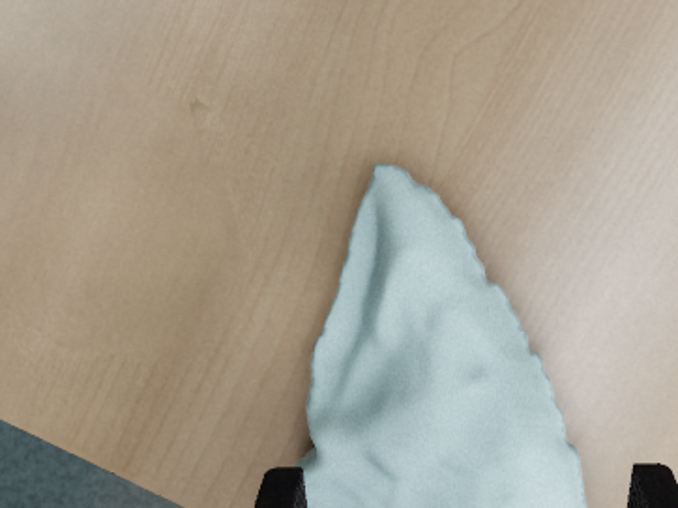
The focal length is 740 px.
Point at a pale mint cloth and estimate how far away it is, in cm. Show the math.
Location: (448, 415)
Edges: (305, 411), (544, 373)
Span in the image = sqrt((544 - 305)**2 + (411 - 373)**2) = 242 px
True span ~ 8.4 cm
Depth = focal length * true span / span in the image = 740 * 8.4 / 242 = 25.7 cm
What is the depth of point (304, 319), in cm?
26.5
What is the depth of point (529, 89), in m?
0.259
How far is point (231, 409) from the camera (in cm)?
26.8
